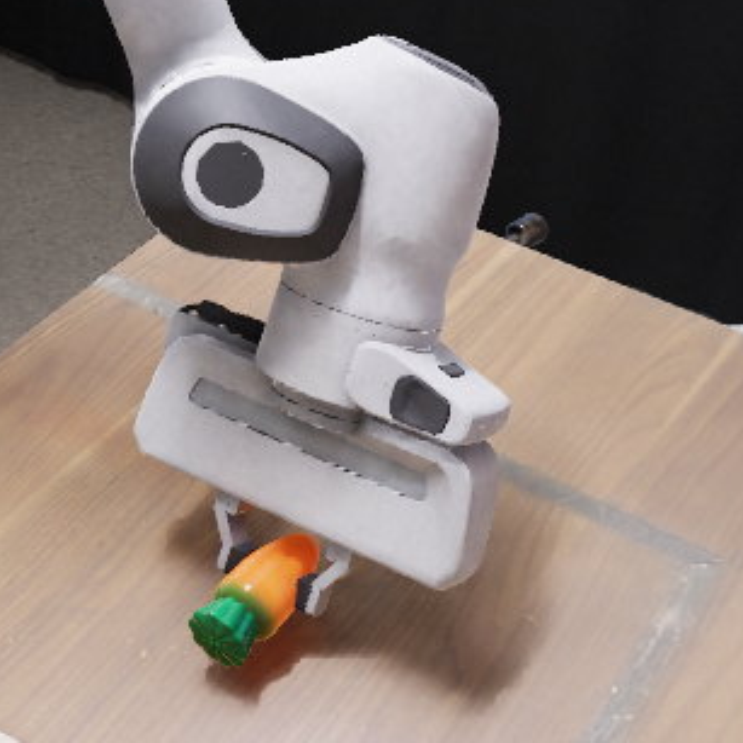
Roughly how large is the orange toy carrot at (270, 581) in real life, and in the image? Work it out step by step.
Physical span ≈ 8.7 cm
Endpoints: (205, 651), (311, 539)
Apparent span = √((311 − 205)² + (651 − 539)²) = 154 px
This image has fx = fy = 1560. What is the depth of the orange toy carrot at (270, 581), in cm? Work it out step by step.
Distance from the camera = focal length × physical span ÷ apparent span = 1560 × 8.7 ÷ 154 = 88.1 cm
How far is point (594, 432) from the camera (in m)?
0.990
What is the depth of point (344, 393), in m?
0.778
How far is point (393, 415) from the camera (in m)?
0.770
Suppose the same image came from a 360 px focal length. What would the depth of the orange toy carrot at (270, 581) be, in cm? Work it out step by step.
Distance from the camera = focal length × physical span ÷ apparent span = 360 × 8.7 ÷ 154 = 20.3 cm
